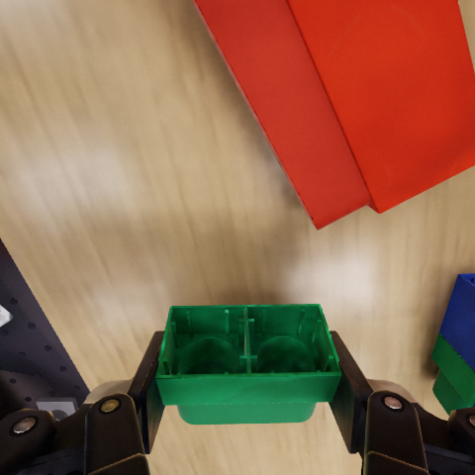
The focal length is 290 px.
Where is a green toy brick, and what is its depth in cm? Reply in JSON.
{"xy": [251, 348], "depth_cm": 12.3}
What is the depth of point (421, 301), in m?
0.152
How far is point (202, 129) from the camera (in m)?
0.117
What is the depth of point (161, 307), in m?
0.153
